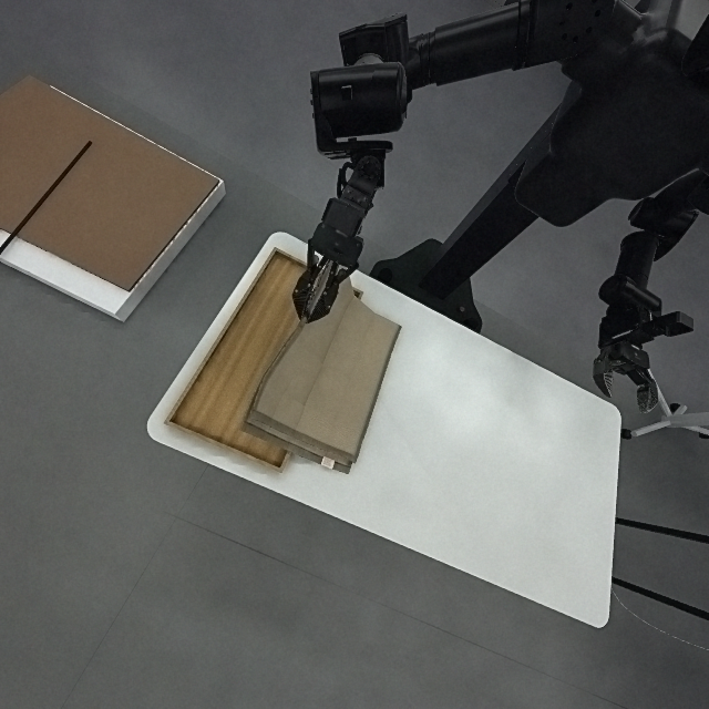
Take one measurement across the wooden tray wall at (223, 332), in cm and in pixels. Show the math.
Physical size ≈ 48.7 cm
Edge pixels: (166, 424), (276, 247)
Size in pixels = √((276 − 166)² + (424 − 247)²) = 208 px
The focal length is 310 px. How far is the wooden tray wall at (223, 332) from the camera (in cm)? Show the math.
Depth = focal length × physical size / size in pixels = 310 × 48.7 / 208 = 72.6 cm
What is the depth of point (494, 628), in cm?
146.0
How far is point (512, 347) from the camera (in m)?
1.946
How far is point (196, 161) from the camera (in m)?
1.734
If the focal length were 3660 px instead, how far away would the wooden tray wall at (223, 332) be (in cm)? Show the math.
Depth = focal length × physical size / size in pixels = 3660 × 48.7 / 208 = 856.9 cm
